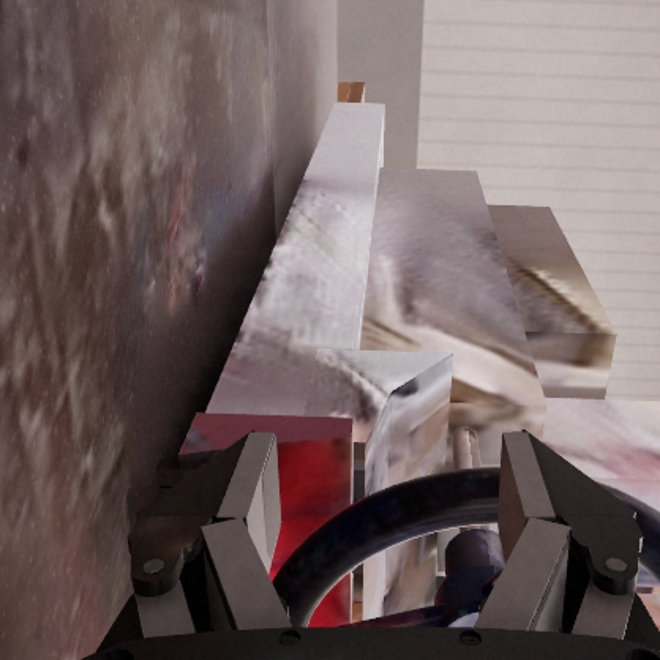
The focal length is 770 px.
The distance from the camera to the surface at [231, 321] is 67.2 centimetres.
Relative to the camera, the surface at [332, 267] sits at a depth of 62.9 centimetres.
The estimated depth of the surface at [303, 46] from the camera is 110.0 centimetres.
